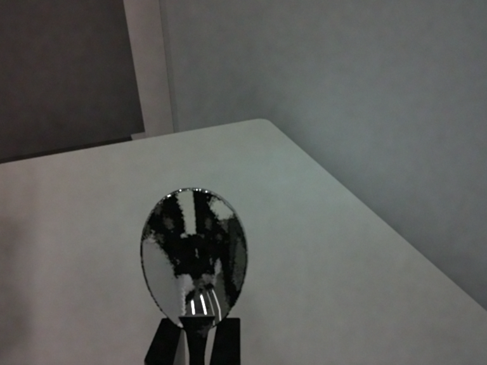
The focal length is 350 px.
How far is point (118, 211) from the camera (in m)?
0.47
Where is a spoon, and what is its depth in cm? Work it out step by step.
Position in the image: (209, 259)
Opposite edges: (143, 276), (245, 276)
Size in pixels = 245 - 143 = 102 px
Real size ≈ 2.6 cm
Depth = focal length × real size / size in pixels = 350 × 2.6 / 102 = 8.9 cm
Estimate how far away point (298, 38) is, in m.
0.58
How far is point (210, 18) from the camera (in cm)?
95.1
